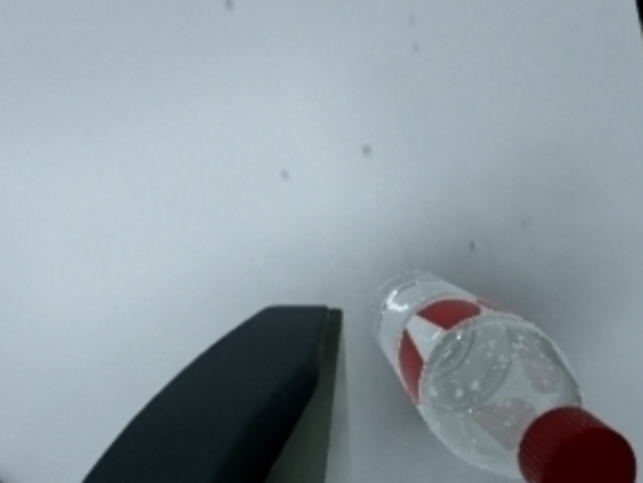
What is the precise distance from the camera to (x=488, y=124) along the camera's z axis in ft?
1.131

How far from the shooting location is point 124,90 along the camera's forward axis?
33.5cm

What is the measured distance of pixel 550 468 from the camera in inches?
4.93

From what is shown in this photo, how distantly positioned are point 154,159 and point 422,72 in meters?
0.187

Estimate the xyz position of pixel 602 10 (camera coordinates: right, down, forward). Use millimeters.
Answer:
(206, -164, 343)

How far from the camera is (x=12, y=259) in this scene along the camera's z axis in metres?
0.339

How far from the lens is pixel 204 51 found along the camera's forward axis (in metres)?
0.335

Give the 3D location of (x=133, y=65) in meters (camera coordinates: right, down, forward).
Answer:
(-0.111, -0.107, 0.334)

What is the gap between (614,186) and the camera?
1.152 feet

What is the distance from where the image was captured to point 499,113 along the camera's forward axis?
34.4 centimetres

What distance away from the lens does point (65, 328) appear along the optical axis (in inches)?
13.49
